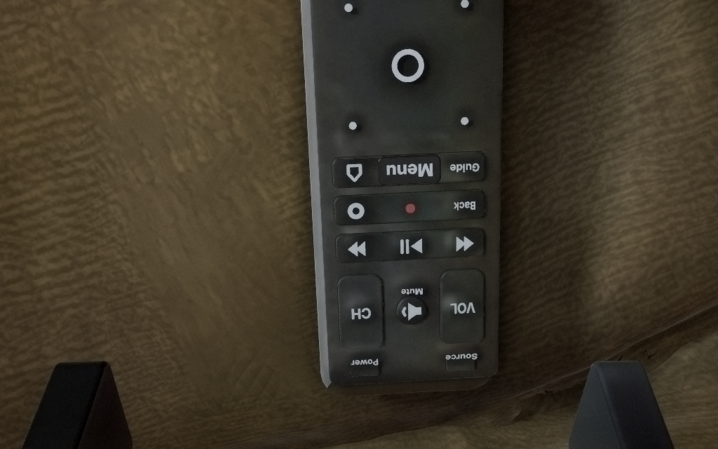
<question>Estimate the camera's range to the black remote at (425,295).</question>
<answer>186mm</answer>
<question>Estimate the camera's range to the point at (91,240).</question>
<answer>208mm</answer>
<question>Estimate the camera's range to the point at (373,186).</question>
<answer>178mm</answer>
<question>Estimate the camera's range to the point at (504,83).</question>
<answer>197mm</answer>
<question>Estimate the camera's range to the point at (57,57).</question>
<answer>195mm</answer>
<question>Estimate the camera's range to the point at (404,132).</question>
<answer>176mm</answer>
